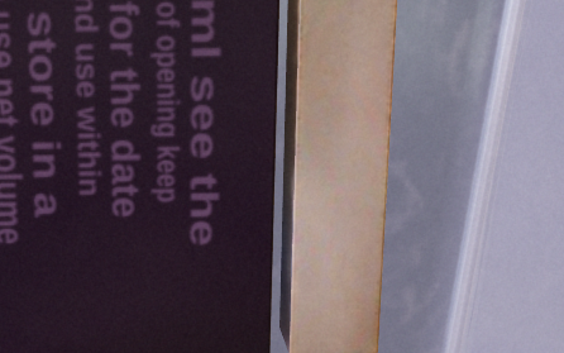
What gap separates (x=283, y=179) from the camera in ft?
0.54

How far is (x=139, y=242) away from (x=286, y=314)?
0.03 meters

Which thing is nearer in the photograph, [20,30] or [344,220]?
[20,30]

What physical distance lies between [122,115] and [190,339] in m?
0.05

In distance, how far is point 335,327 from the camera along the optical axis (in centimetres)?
16.4

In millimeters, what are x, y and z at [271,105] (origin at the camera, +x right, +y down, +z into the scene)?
(-2, -13, 149)

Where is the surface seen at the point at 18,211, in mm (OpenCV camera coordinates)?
(-50, 7, 147)

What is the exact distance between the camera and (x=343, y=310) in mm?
163

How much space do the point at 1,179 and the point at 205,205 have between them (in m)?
0.04

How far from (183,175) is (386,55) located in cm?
4.3

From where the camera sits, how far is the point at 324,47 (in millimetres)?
148

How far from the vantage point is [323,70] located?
0.15 m

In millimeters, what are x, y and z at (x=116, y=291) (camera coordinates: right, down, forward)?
(-32, 22, 154)

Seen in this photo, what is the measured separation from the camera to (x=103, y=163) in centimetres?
14.7

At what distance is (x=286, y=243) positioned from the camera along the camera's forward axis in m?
0.16

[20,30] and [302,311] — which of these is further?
[302,311]

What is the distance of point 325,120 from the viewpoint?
0.498 ft

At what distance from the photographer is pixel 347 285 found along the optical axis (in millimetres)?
162
